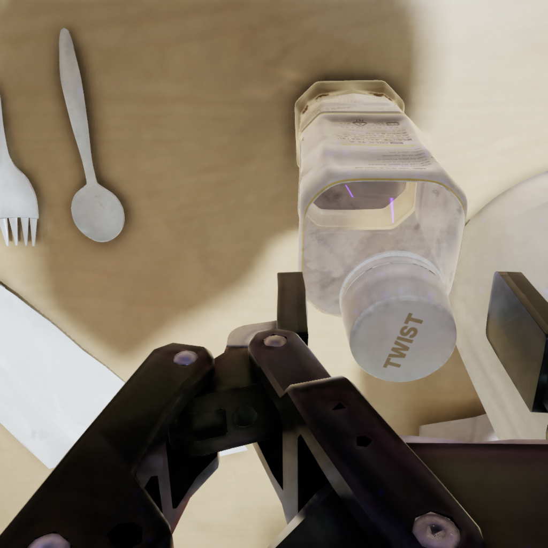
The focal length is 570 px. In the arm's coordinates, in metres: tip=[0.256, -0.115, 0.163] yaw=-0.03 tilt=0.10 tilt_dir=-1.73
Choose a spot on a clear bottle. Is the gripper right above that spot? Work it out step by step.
Clear bottle: at (372, 150)
Going straight down, the gripper lands at: (352, 147)
Offset right in the picture ≈ -0.001 m
Offset up in the picture ≈ 0.024 m
Picture right, in the arm's axes = (cos(yaw), sin(yaw)) = (cos(-0.03), sin(-0.03)) = (1.000, -0.030)
Picture up, in the arm's axes = (-sin(yaw), cos(yaw)) = (0.030, 1.000)
Move = offset right · picture right + offset up · picture up = -0.001 · (1.000, -0.030) + 0.024 · (0.030, 1.000) = (0.000, 0.024) m
Target = tip + move = (0.256, -0.115) + (0.000, 0.024) = (0.256, -0.091) m
Distance to move = √(0.000² + 0.024²) = 0.024 m
Lined up (within 0.02 m)? 0.024 ≥ 0.02, so no
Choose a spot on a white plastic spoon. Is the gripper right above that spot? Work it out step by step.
White plastic spoon: at (98, 203)
Going straight down, the gripper lands at: (352, 147)
Offset right in the picture ≈ -0.159 m
Offset up in the picture ≈ -0.051 m
Picture right, in the arm's axes = (cos(yaw), sin(yaw)) = (cos(-0.03), sin(-0.03)) = (1.000, -0.030)
Picture up, in the arm's axes = (-sin(yaw), cos(yaw)) = (0.030, 1.000)
Move = offset right · picture right + offset up · picture up = -0.159 · (1.000, -0.030) + (-0.051) · (0.030, 1.000) = (-0.161, -0.046) m
Target = tip + move = (0.256, -0.115) + (-0.161, -0.046) = (0.095, -0.161) m
Distance to move = √((-0.161)² + (-0.046)²) = 0.167 m
Lined up (within 0.02 m)? 0.167 ≥ 0.02, so no
